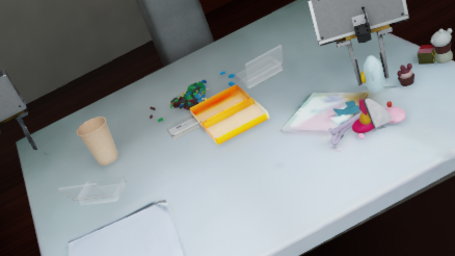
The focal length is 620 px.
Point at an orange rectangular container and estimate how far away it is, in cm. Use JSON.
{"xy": [220, 111], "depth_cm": 143.5}
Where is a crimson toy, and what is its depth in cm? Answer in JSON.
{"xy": [374, 117], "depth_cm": 113.4}
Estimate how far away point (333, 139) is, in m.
1.158
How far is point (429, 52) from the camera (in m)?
1.251
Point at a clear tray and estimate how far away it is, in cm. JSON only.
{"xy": [265, 69], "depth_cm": 144.2}
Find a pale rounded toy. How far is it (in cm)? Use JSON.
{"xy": [375, 85], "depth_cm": 118.2}
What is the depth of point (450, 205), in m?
1.994
